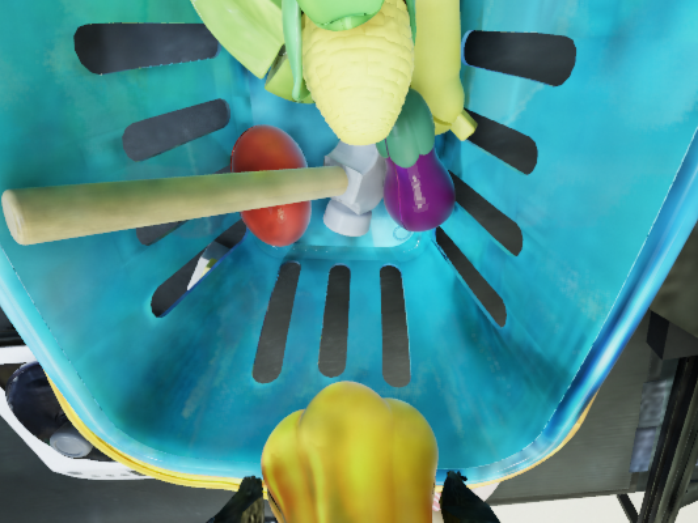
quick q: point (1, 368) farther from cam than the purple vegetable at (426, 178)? yes
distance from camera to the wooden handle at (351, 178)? 186 mm
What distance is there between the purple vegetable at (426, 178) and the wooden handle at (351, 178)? 36 mm
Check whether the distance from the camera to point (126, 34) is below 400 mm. yes
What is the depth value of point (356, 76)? 118 mm
